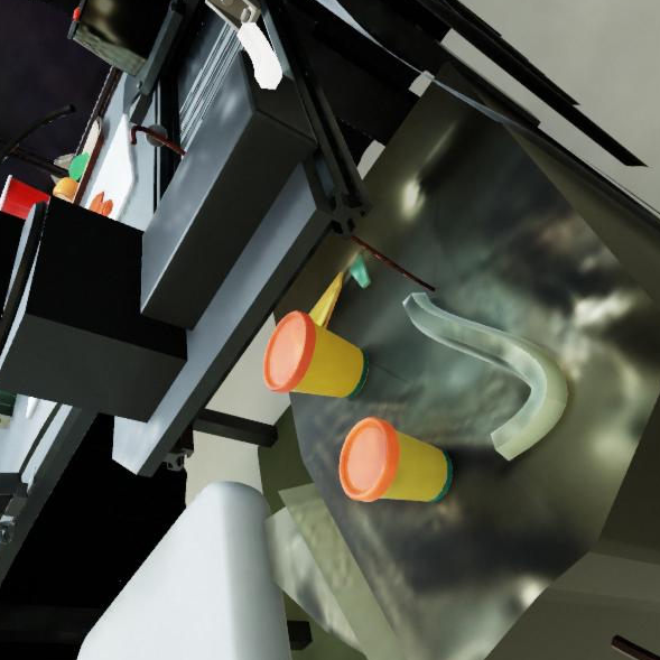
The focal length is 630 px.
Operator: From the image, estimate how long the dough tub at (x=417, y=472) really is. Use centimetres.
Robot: approx. 7.2 cm
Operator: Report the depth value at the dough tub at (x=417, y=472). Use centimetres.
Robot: approx. 38.4 cm
